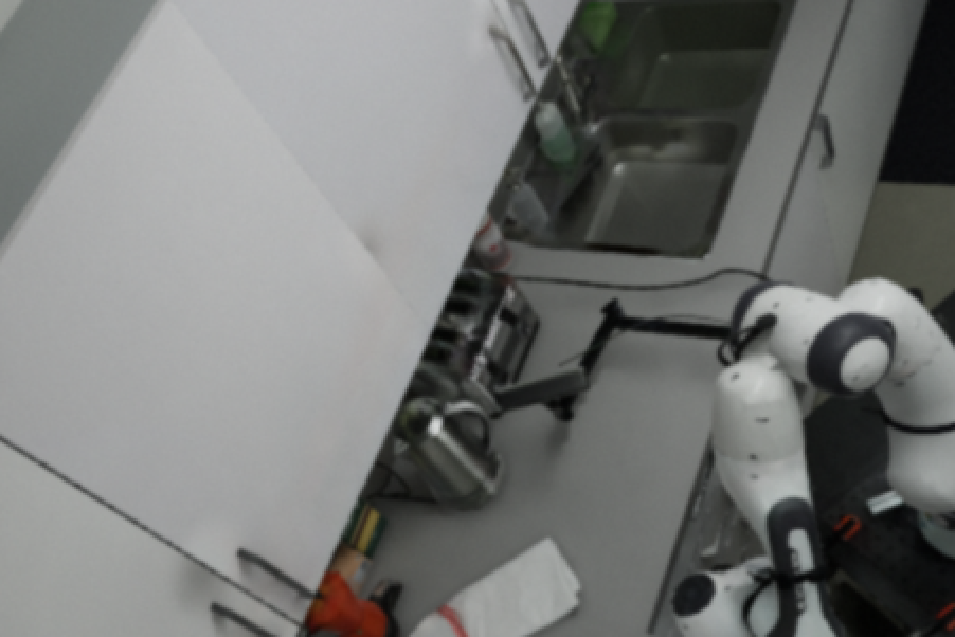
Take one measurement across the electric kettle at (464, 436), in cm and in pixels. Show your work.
Physical size ≈ 18.0 cm
Edges: (422, 476), (488, 415)
Size in the image = √((488 − 422)² + (476 − 415)²) = 90 px
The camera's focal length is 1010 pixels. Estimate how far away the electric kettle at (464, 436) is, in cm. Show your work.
Distance = focal length × physical size ÷ size in the image = 1010 × 18.0 ÷ 90 = 202.0 cm
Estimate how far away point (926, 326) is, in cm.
127.9
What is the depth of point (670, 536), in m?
1.872
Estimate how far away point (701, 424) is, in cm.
195.8
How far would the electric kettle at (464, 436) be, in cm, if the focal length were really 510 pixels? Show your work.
Distance = focal length × physical size ÷ size in the image = 510 × 18.0 ÷ 90 = 102.0 cm
